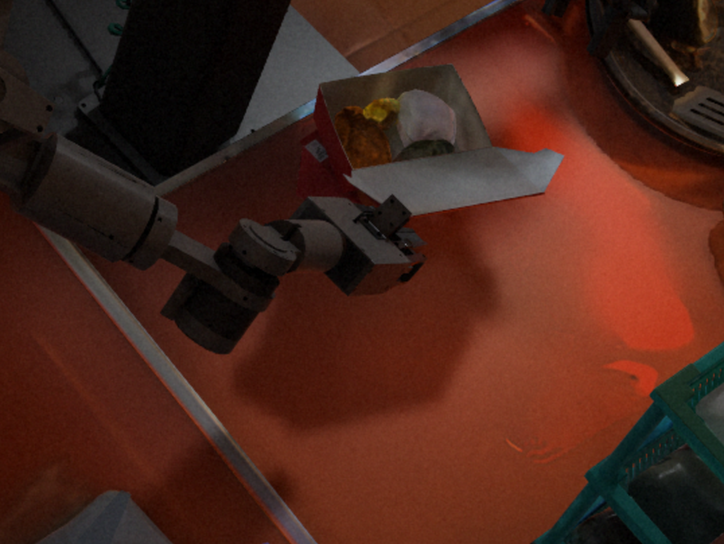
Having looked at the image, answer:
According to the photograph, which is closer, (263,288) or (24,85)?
(24,85)

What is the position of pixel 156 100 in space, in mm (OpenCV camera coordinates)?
(-255, -213, 2690)

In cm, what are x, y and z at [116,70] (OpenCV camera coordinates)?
(-30.9, -25.3, 271.9)

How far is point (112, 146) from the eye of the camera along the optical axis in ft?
9.15

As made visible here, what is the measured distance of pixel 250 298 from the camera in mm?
1793

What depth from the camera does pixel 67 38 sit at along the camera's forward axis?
286.4cm

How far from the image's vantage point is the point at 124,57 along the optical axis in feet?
8.82

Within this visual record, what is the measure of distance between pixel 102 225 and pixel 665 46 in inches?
41.57

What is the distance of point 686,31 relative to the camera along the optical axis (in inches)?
101.10

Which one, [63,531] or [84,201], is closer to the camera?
[84,201]

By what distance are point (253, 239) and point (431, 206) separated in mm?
451

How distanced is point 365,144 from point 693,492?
0.69 m

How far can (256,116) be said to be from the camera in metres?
2.88

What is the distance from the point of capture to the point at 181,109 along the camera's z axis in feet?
8.74

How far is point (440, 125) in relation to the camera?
2340 millimetres

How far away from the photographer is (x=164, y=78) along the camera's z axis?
2.65m

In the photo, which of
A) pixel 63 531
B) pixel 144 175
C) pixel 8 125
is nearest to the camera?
pixel 8 125

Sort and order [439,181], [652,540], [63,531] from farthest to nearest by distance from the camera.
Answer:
1. [439,181]
2. [63,531]
3. [652,540]

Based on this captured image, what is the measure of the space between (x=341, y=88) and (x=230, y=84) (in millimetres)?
377

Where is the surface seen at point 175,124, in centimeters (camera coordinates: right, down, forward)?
(-23.2, -18.3, 269.0)

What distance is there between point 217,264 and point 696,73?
3.179 ft

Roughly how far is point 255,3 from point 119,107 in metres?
0.32
